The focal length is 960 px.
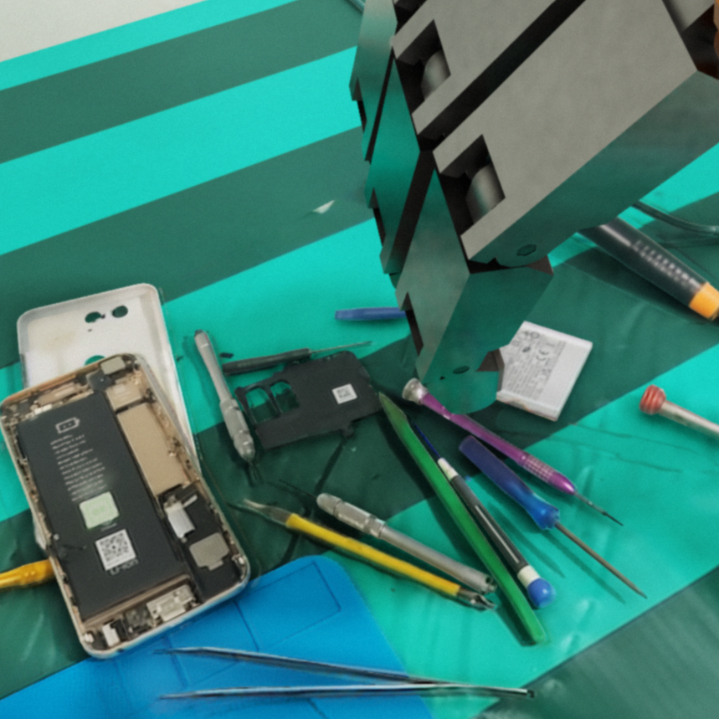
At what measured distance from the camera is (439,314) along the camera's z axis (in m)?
0.251

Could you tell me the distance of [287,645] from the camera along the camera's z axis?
38.2 cm

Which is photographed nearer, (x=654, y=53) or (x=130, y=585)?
(x=654, y=53)

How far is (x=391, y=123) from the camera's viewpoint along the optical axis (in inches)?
10.45

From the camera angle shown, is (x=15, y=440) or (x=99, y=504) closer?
(x=99, y=504)

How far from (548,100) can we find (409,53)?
0.056 metres

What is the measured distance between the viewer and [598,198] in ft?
0.676

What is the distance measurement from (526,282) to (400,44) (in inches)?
2.74

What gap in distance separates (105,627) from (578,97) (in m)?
0.287

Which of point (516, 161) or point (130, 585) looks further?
point (130, 585)

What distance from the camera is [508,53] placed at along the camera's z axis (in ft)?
0.703

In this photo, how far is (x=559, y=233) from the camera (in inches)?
8.49

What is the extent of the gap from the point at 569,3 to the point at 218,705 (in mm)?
283

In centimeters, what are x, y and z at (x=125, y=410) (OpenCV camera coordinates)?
(-11.4, 2.5, 46.3)

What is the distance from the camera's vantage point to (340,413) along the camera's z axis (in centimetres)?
46.1

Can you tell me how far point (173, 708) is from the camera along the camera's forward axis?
367 millimetres

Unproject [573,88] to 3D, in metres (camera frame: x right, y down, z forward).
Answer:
(0.044, -0.056, 0.196)
